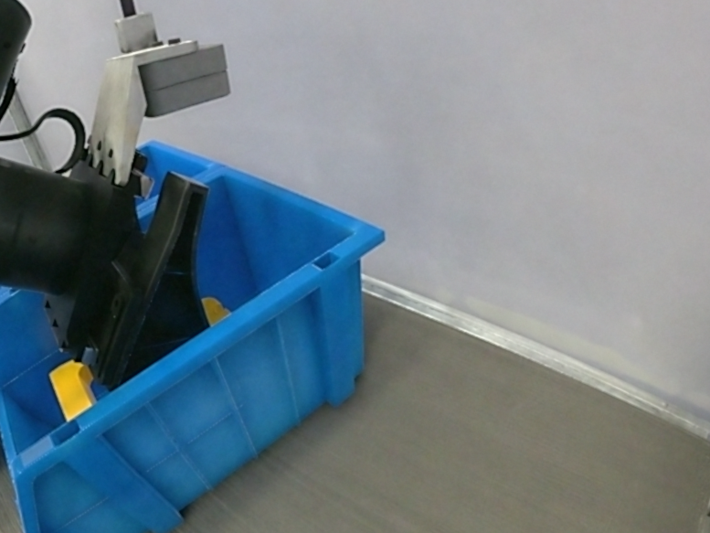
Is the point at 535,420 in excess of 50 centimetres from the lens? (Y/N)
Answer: N
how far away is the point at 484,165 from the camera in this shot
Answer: 27.9 centimetres
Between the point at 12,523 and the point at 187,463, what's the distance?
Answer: 15.8 centimetres
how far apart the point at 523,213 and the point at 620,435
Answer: 16.0 centimetres
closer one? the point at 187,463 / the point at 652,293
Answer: the point at 187,463
